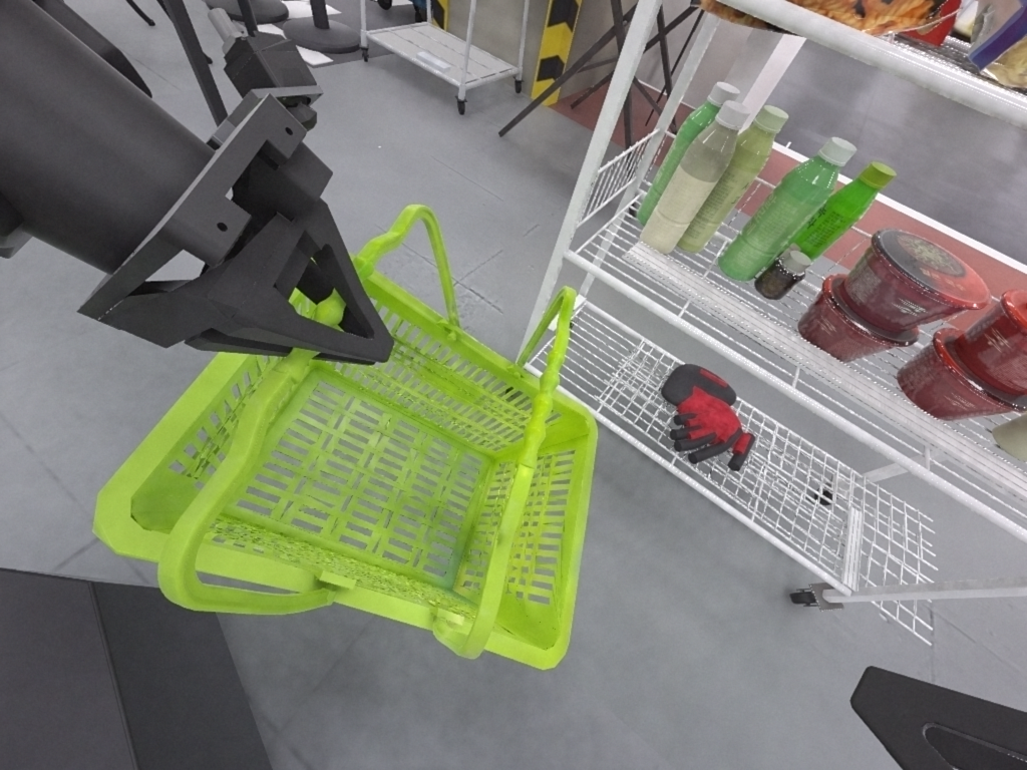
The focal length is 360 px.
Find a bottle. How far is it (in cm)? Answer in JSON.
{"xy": [664, 238], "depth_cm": 51.2}
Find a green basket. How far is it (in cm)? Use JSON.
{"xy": [168, 517], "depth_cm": 23.9}
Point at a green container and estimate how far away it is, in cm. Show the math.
Location: (809, 197)
Edge pixels: (762, 202), (796, 232)
Span in pixels = √((796 − 762)² + (232 − 202)²) = 45 px
Real span ≈ 5.8 cm
Distance = focal length × real span / span in pixels = 360 × 5.8 / 45 = 46.4 cm
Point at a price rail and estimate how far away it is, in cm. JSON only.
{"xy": [937, 435], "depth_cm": 43.4}
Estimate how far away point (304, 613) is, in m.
0.54
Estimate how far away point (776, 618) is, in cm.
66.1
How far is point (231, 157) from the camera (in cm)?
10.5
